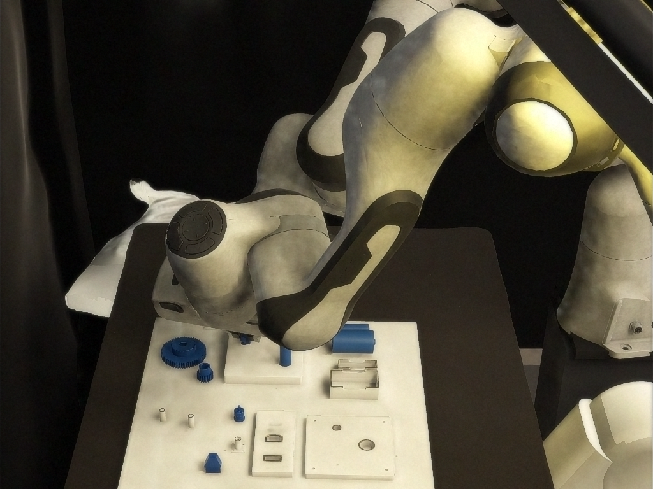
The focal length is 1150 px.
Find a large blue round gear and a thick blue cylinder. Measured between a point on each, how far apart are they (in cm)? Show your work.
Large blue round gear: at (173, 351), depth ≈ 160.3 cm
Thick blue cylinder: at (352, 343), depth ≈ 161.3 cm
Gap across the image ≈ 24.9 cm
Depth gap = 161.3 − 160.3 = 1.0 cm
Straight-line distance = √(gap across the image² + depth gap²) = √(24.9² + 1.0²) = 24.9 cm
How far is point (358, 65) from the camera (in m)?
1.504
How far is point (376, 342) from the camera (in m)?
1.655
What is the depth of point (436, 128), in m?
1.075
